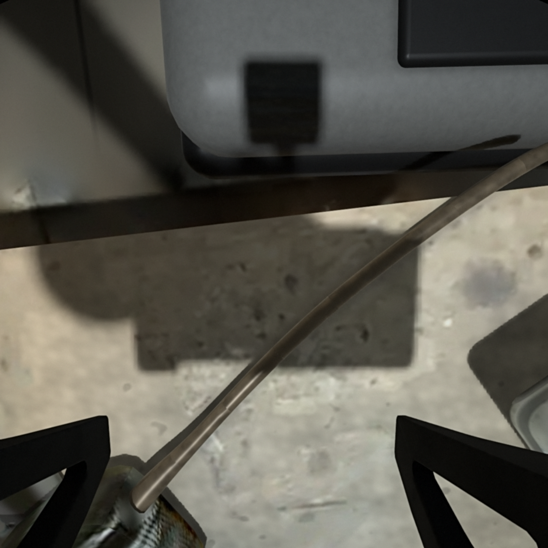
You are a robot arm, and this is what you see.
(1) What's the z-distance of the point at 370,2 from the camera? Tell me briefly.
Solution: The scene depth at the point at 370,2 is 8.0 in.
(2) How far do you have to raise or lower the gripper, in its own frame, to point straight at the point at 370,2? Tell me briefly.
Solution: Shift 7.2 in up.
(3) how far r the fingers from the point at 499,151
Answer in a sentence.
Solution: The gap from the gripper tips to the point at 499,151 is around 12.1 in.
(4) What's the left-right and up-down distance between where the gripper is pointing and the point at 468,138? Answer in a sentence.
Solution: The horizontal and vertical correction to target the point at 468,138 is 5.2 in to the right and 4.6 in up.
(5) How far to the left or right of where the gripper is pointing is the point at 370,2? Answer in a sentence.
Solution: The left/right displacement of the point at 370,2 relative to the tool tip is 2.3 in to the right.
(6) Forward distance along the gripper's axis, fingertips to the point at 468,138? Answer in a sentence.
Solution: The point at 468,138 lies ahead of the gripper tips, along the gripper axis, by 5.6 in.
